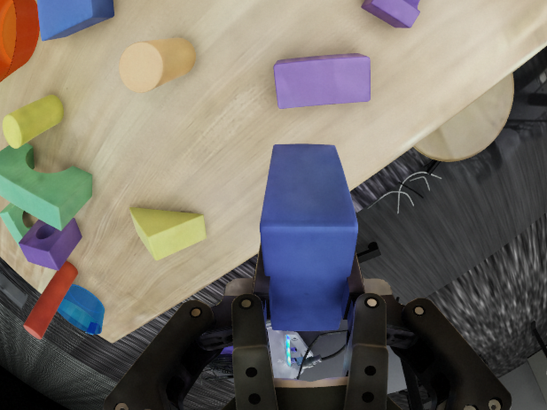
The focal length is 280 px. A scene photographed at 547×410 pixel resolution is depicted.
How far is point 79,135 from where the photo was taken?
283 millimetres

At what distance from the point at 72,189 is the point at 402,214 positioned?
1.580 metres

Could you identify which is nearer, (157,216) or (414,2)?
(414,2)

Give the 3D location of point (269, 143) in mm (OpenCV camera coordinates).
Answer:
(-4, -61, 280)

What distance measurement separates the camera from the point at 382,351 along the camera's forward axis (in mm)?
78

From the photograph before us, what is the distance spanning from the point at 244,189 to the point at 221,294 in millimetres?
1844

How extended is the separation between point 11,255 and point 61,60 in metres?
0.508

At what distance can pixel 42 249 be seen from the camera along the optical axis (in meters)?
0.297

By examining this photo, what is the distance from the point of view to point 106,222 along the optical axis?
35.8 cm

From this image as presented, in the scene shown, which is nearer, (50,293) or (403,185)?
(50,293)

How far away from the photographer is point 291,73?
0.204 metres

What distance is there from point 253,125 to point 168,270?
10.30 inches

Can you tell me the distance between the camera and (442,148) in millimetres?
576

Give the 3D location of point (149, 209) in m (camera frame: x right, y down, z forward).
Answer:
(-0.157, 0.007, 0.335)

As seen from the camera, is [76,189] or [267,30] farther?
[76,189]

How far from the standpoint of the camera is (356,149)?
0.277m

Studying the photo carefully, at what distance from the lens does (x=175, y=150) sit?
0.952ft
